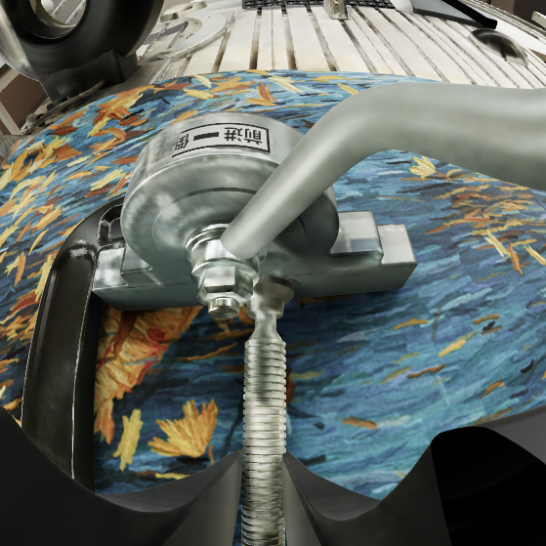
Operator: What's the depth of the metal clamp at pixel (246, 213) in this frame? Tell me briefly.
Robot: Depth: 77 mm.
Operator: Can you tell how far the point at (246, 482) is from the camera? Tell me briefly.
Robot: Approximately 95 mm.
Operator: How far off is the point at (235, 255) from whoever took this picture? Tell me briefly.
Robot: Somewhere near 87 mm.
Operator: Is the point at (343, 48) less than 100 mm from the camera?
Robot: No
